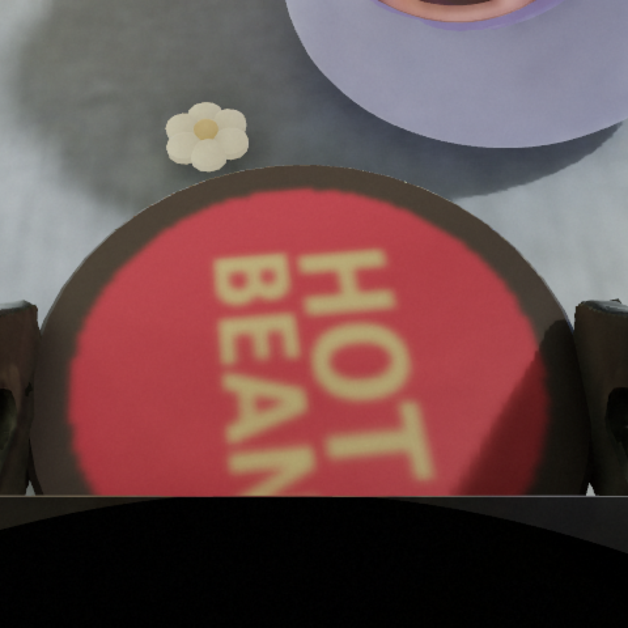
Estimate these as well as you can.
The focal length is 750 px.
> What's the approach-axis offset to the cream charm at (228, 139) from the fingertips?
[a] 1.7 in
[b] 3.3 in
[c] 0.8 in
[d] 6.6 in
[b] 3.3 in
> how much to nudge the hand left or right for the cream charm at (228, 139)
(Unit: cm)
Left 1.5 cm
